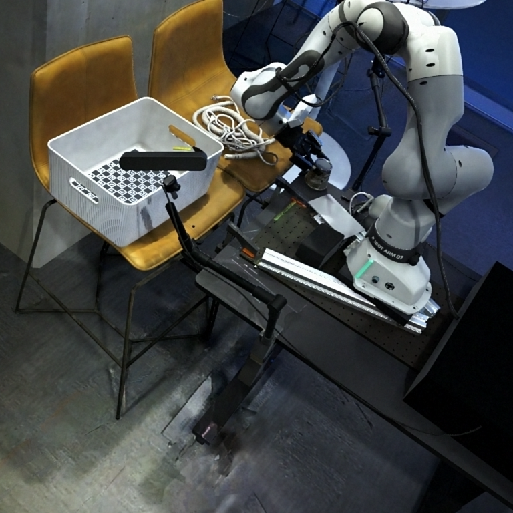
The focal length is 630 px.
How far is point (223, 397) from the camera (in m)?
2.083
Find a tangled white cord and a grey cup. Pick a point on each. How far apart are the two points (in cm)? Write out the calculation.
Tangled white cord: pixel (228, 128), depth: about 195.7 cm
Grey cup: pixel (322, 181), depth: about 181.5 cm
Gap across the image: about 32.1 cm
Depth gap = 195.7 - 181.5 = 14.2 cm
Straight-line distance = sqrt(gap across the image^2 + depth gap^2) = sqrt(32.1^2 + 14.2^2) = 35.1 cm
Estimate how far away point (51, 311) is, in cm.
224.3
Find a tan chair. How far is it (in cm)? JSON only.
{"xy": [107, 85], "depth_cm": 174.6}
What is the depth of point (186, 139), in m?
1.882
